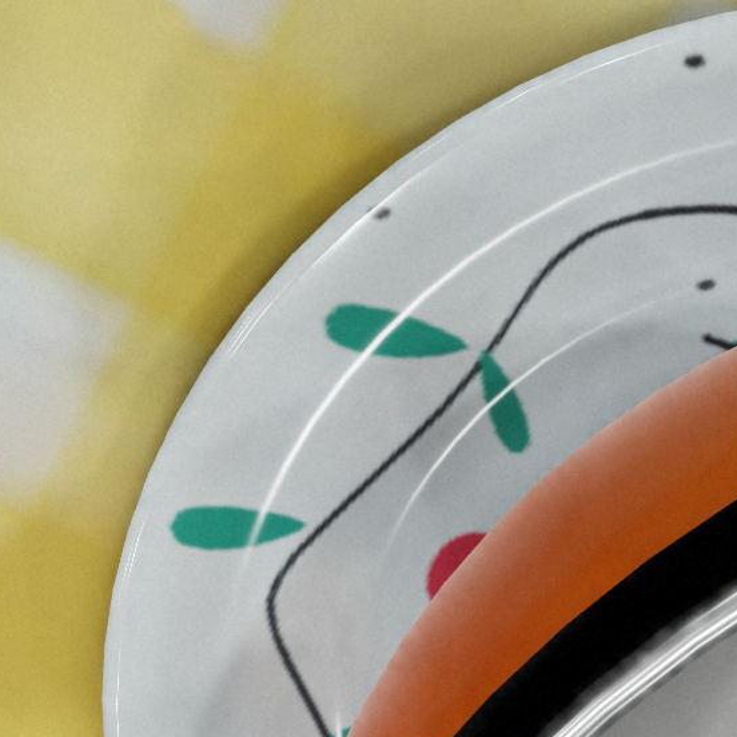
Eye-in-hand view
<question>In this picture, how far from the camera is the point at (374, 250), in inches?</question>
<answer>5.9 in.</answer>
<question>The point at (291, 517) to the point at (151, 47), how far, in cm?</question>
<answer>4.5 cm.</answer>
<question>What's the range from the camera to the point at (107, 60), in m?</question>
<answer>0.155 m.</answer>
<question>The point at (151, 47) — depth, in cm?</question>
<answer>15.5 cm.</answer>
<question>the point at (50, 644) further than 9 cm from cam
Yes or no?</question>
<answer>Yes.</answer>
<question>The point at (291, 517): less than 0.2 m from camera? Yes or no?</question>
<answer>Yes.</answer>
